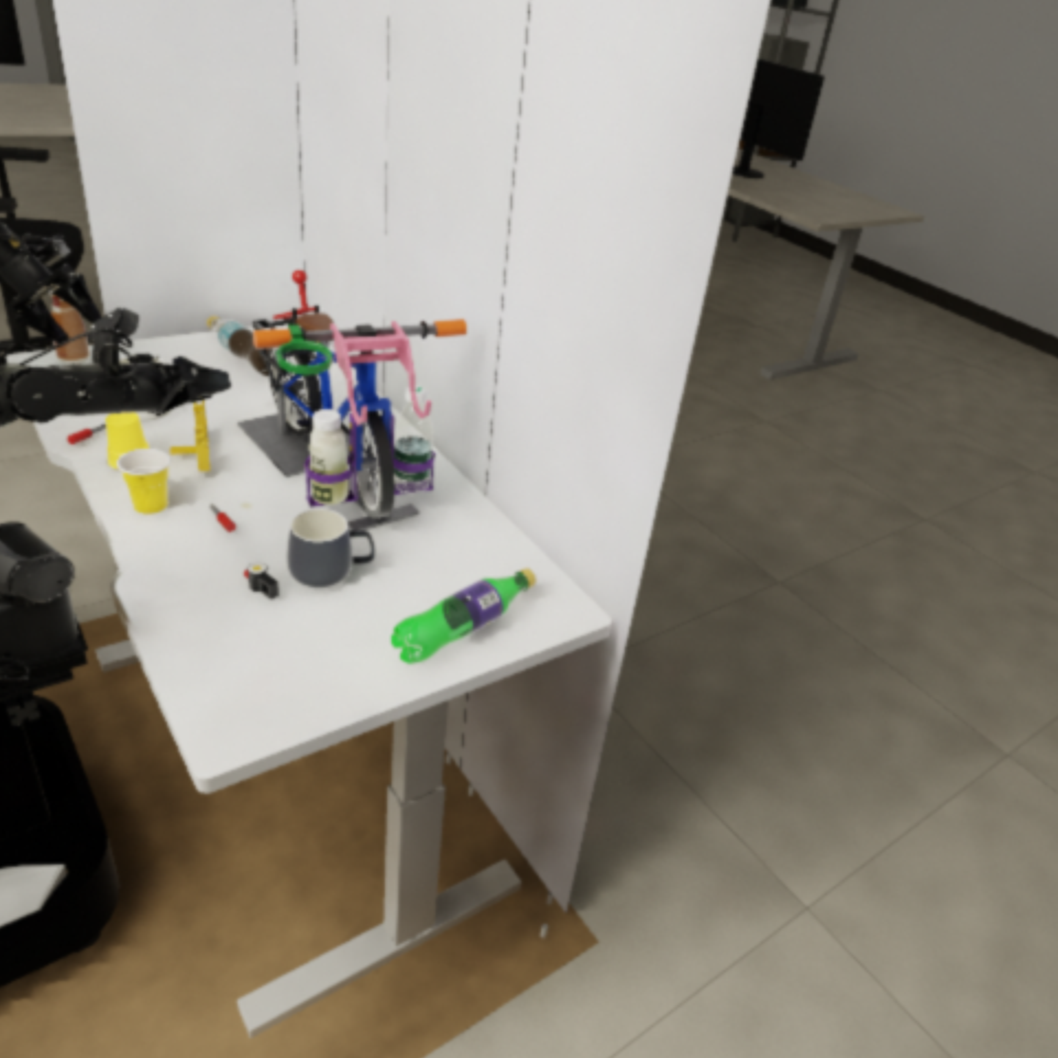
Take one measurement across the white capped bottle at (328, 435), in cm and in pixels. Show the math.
Physical span ≈ 10.0 cm
Edge pixels: (328, 409), (328, 474)
Apparent span = 474 - 409 = 65 px
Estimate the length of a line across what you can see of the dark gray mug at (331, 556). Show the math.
Physical span ≈ 11.2 cm
Edge pixels: (331, 510), (331, 584)
Apparent span = 584 - 510 = 74 px
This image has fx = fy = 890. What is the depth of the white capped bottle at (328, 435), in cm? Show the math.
Distance from the camera = focal length · physical span / apparent span = 890 · 10.0 / 65 = 136.9 cm
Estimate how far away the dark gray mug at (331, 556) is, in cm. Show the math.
Distance from the camera = focal length · physical span / apparent span = 890 · 11.2 / 74 = 134.7 cm
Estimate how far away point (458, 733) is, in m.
1.925
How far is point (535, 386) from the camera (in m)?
1.355
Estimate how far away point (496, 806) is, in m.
1.859
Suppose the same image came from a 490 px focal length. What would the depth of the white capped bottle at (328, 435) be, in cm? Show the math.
Distance from the camera = focal length · physical span / apparent span = 490 · 10.0 / 65 = 75.4 cm
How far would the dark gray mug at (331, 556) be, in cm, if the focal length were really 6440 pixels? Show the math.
Distance from the camera = focal length · physical span / apparent span = 6440 · 11.2 / 74 = 974.7 cm
